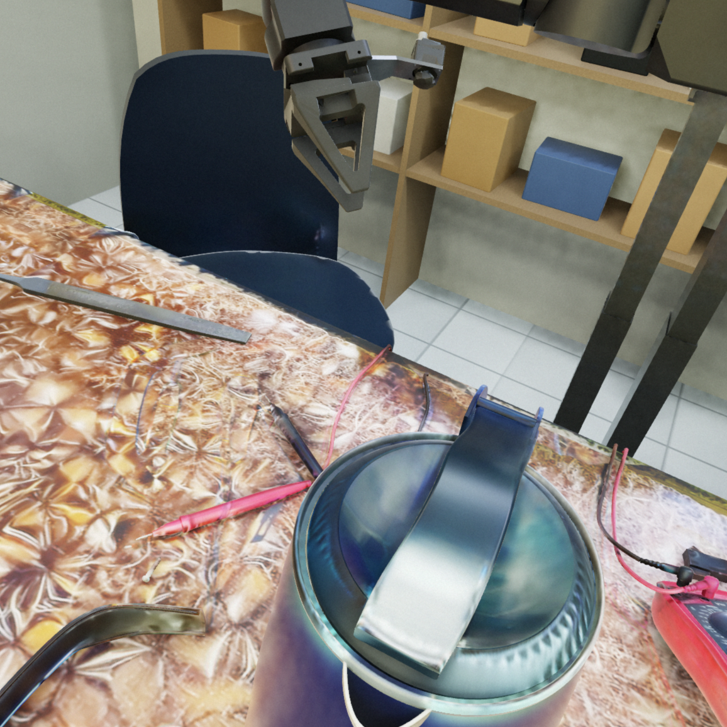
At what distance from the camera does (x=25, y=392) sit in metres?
0.578

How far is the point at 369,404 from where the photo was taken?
24.34 inches

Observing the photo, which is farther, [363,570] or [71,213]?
[71,213]

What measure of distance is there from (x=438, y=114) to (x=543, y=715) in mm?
2228

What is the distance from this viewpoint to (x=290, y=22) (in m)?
0.472

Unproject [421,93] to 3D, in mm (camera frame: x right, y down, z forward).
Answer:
(184, -862, 1997)

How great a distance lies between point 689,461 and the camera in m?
2.074

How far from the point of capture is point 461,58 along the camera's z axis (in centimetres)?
217.8

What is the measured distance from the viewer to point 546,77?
2080 mm

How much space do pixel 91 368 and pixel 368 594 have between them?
1.580 feet

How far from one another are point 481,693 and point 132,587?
0.320 meters

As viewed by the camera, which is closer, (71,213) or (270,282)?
(71,213)

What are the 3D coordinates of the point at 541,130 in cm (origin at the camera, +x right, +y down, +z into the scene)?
(62.1, -81.1, 217.6)

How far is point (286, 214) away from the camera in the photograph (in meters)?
1.688

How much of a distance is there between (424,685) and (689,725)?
32.1 cm

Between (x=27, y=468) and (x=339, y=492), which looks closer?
(x=339, y=492)

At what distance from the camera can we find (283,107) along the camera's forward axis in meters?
1.538
